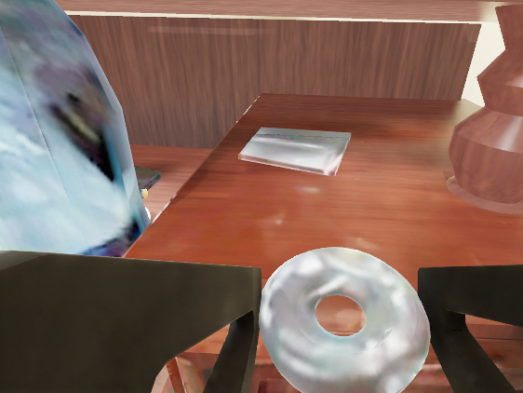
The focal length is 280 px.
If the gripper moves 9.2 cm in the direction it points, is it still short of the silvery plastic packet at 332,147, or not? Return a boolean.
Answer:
true
